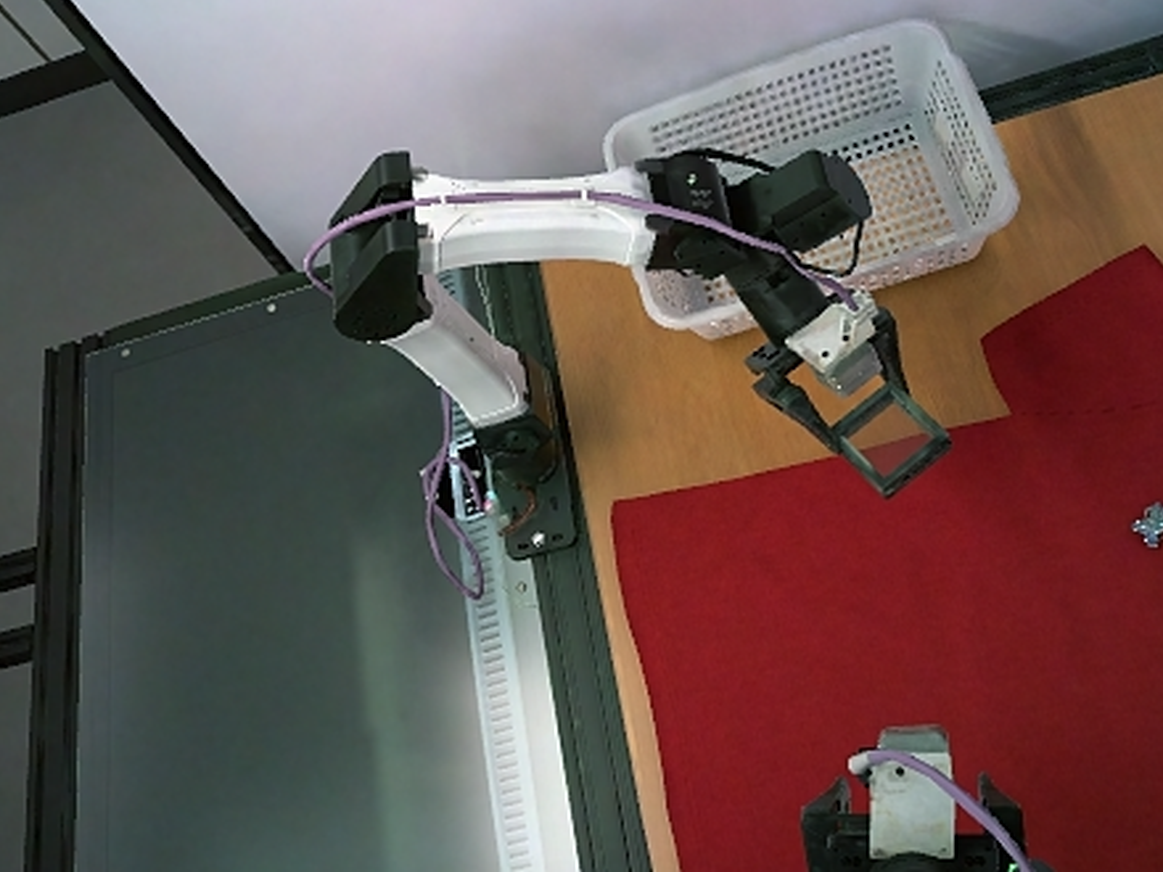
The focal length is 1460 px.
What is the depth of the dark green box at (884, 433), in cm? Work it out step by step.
Real size ≈ 7.3 cm
Opposite edges: (856, 405), (922, 471)
Apparent size = √((922 − 856)² + (471 − 405)²) = 93 px
Depth = focal length × real size / apparent size = 1460 × 7.3 / 93 = 114.6 cm
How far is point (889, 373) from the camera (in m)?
1.18
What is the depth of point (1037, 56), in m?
1.52
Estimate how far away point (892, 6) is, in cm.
142.7
